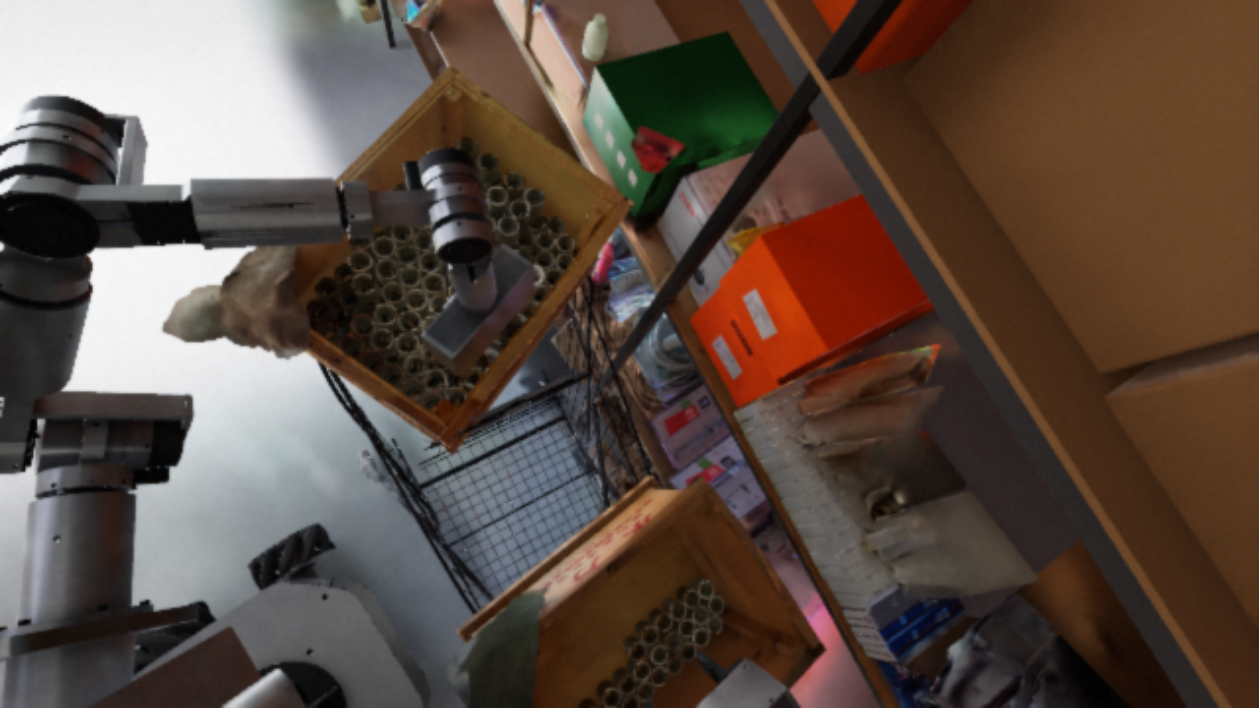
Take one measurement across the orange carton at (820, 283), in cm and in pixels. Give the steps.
True size ≈ 15.1 cm
Edge pixels: (789, 224), (850, 341)
Size in pixels = √((850 - 789)² + (341 - 224)²) = 132 px
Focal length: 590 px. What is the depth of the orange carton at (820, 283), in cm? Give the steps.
Depth = focal length · true size / size in pixels = 590 · 15.1 / 132 = 67.5 cm
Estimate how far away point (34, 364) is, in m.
0.50
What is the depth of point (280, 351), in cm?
68.3
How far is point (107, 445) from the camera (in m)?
0.61
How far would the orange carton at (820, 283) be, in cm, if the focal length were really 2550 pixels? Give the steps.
Depth = focal length · true size / size in pixels = 2550 · 15.1 / 132 = 291.7 cm
